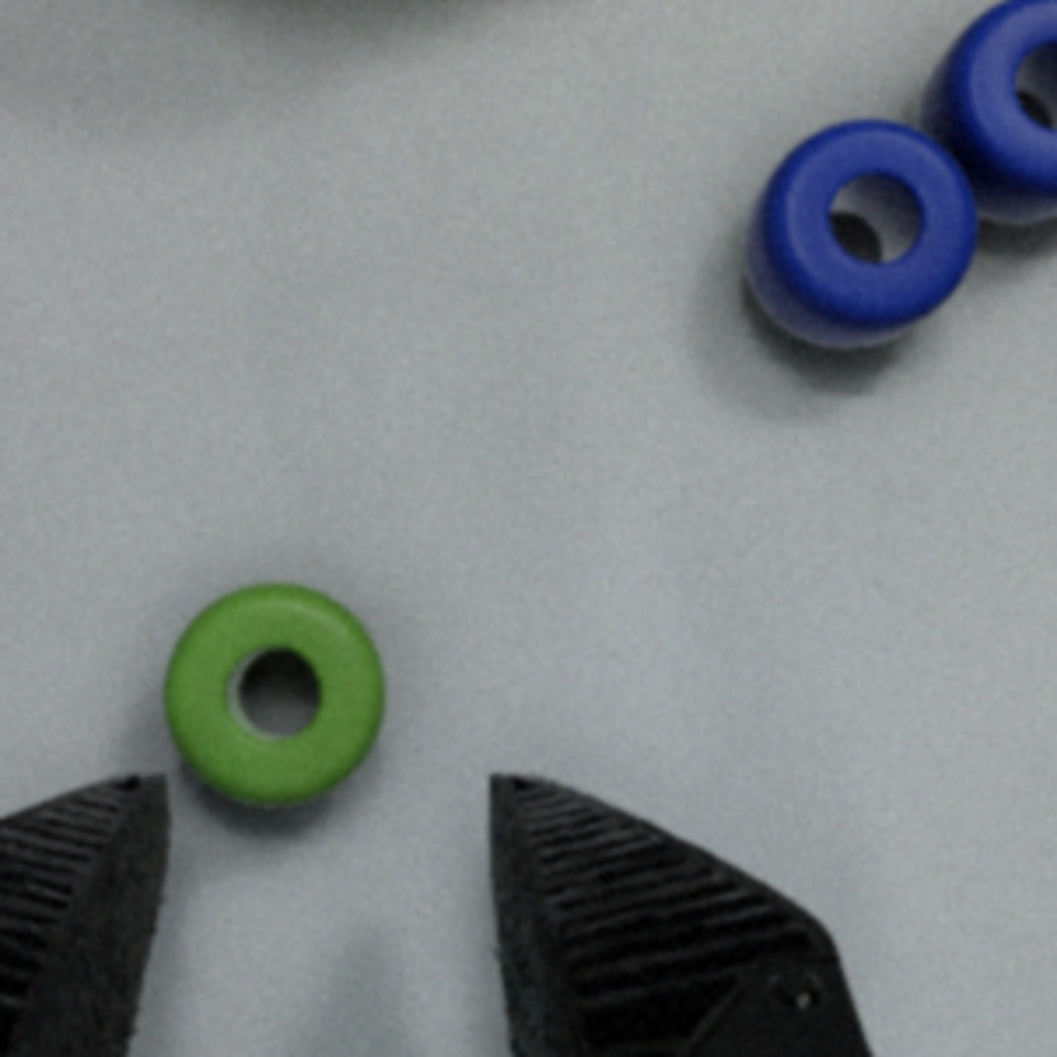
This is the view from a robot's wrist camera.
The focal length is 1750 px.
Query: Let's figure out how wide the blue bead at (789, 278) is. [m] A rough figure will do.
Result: Probably around 0.03 metres.
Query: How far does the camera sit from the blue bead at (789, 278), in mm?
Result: Looks like 223 millimetres.
